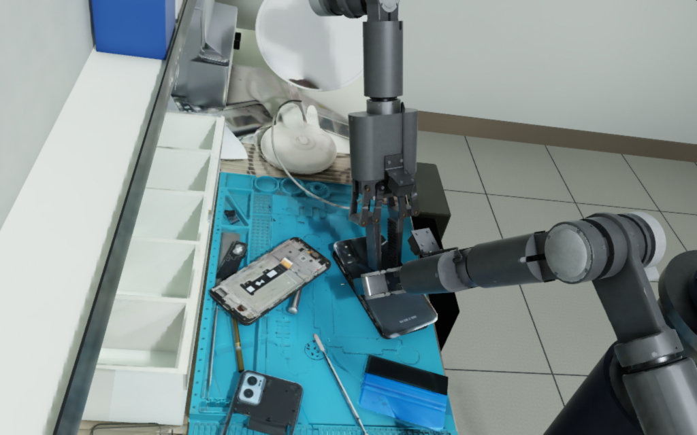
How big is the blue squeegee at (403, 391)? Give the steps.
True span ≈ 10.2 cm
Edges: (362, 380), (446, 404)
Span in the image = √((446 - 362)² + (404 - 380)²) = 87 px
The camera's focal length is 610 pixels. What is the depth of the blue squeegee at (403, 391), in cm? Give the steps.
Distance = focal length · true span / span in the image = 610 · 10.2 / 87 = 71.5 cm
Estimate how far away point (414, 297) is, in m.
0.814
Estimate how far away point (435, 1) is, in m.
2.225
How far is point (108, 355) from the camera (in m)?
0.688
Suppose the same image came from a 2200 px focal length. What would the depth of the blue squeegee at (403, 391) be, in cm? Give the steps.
Distance = focal length · true span / span in the image = 2200 · 10.2 / 87 = 257.9 cm
